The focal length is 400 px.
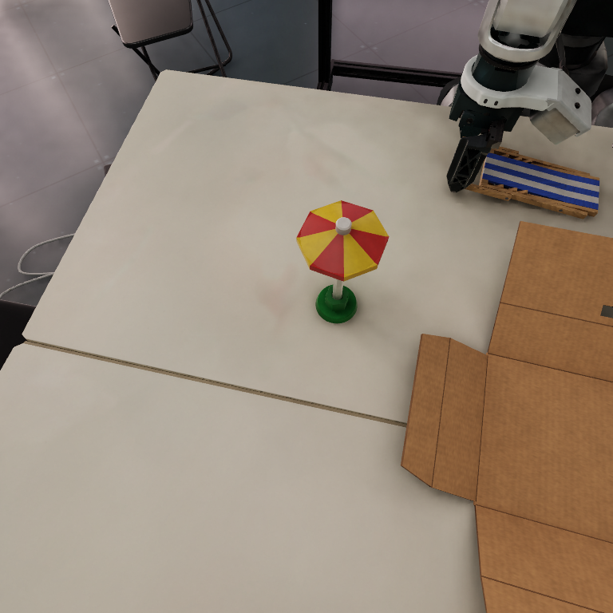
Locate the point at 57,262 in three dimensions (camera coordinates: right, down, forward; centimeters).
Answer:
(-84.7, -15.1, 136.3)

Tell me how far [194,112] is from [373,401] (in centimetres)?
43.0

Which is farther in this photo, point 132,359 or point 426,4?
point 426,4

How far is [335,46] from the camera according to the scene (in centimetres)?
180.4

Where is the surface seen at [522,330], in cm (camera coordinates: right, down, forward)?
(19.8, 2.2, 36.7)

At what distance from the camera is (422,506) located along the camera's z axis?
32.3cm

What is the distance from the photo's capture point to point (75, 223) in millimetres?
1431

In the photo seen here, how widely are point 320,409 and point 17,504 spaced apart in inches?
10.41

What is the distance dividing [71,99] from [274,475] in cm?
197.1

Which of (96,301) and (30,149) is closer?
(96,301)

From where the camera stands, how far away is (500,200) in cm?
44.8

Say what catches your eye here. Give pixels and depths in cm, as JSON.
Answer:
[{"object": "canopy", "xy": [330, 239], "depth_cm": 28.4}, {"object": "deckchair", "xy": [504, 168], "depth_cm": 44.8}]

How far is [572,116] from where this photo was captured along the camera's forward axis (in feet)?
1.145

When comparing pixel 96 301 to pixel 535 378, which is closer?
pixel 535 378

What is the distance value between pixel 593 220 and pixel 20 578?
0.626 metres

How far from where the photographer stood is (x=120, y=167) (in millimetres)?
486

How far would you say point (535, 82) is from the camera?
35.2cm

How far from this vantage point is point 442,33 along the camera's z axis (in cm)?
181.9
